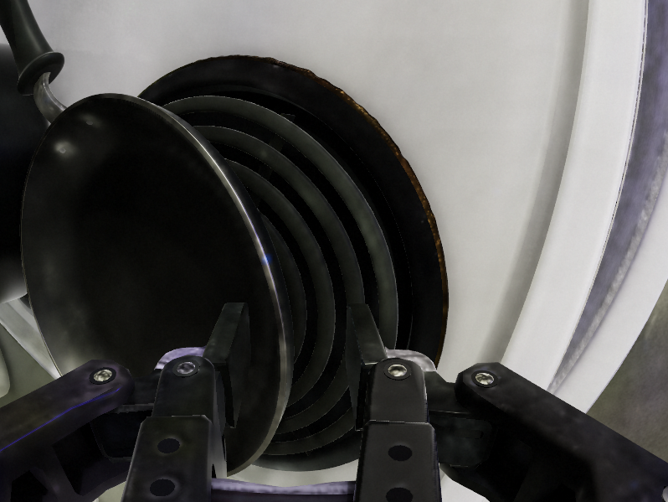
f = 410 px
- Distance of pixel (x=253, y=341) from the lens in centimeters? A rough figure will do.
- approx. 18cm
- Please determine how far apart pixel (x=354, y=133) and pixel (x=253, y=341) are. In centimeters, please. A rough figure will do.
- approx. 10cm
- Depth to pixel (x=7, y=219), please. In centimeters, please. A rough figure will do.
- approx. 20cm
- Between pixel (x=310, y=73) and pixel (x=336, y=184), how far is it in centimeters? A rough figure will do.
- approx. 5cm
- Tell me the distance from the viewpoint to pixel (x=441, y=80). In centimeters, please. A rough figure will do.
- approx. 15cm
